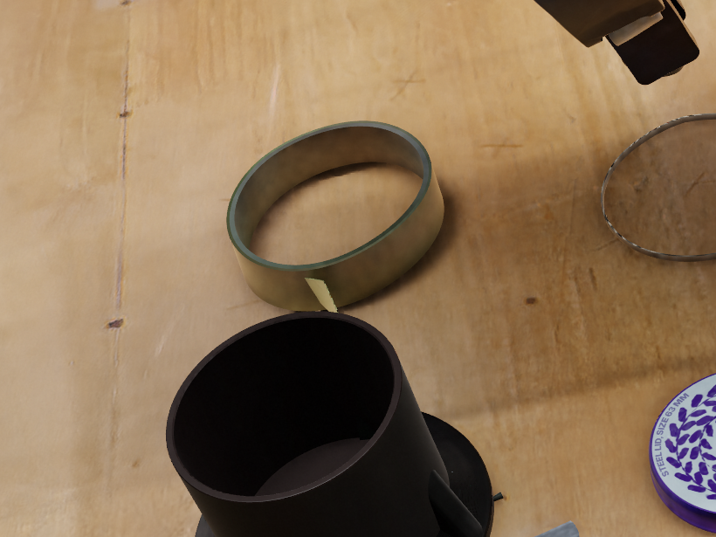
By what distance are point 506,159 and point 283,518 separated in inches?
9.16

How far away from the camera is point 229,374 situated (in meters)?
0.68

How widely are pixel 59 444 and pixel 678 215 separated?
0.25 meters

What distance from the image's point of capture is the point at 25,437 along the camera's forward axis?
767mm

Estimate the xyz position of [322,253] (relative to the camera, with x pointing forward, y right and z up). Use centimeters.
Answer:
(79.5, -1.4, 0.6)

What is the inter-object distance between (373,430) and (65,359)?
0.15 meters

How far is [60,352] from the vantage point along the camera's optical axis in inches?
31.36

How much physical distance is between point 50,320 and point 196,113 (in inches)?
4.97

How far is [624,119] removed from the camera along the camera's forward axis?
802 millimetres

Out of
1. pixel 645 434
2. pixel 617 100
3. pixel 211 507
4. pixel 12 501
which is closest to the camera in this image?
pixel 211 507

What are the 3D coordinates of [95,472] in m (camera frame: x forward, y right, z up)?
(0.743, -0.097, -0.075)

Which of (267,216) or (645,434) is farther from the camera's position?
(267,216)

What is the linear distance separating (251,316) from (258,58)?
16.5 cm

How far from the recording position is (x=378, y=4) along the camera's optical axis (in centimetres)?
90.5

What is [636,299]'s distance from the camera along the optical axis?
0.73m

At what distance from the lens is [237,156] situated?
854 millimetres

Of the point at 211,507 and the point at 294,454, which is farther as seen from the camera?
the point at 294,454

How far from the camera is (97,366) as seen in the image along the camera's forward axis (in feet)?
2.57

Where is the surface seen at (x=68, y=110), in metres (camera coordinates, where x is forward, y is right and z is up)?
(0.913, -0.131, 0.071)

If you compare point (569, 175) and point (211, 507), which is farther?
point (569, 175)

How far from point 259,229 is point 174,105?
104 millimetres

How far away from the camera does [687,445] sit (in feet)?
2.18

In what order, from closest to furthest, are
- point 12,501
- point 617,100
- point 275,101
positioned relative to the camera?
1. point 12,501
2. point 617,100
3. point 275,101
